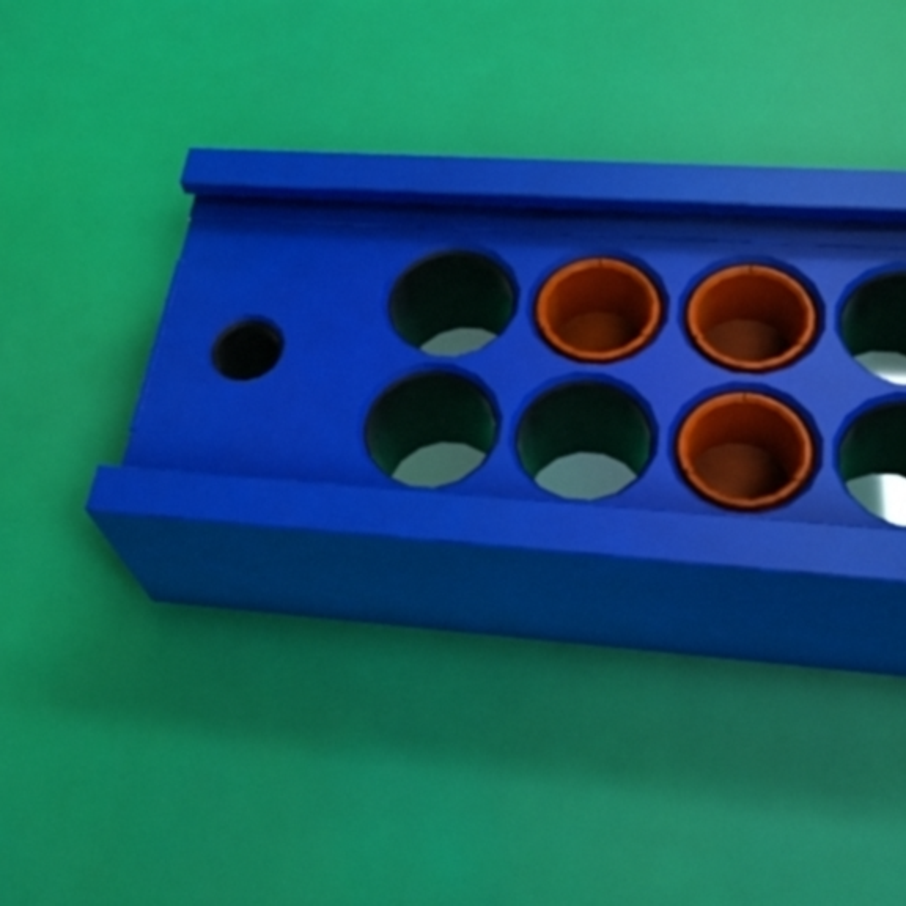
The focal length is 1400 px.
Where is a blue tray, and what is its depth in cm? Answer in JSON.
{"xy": [482, 497], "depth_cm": 17.8}
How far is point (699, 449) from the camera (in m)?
0.196
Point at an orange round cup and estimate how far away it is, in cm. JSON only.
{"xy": [766, 324], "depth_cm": 20.6}
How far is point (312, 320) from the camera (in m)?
0.203
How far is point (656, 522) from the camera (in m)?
0.172
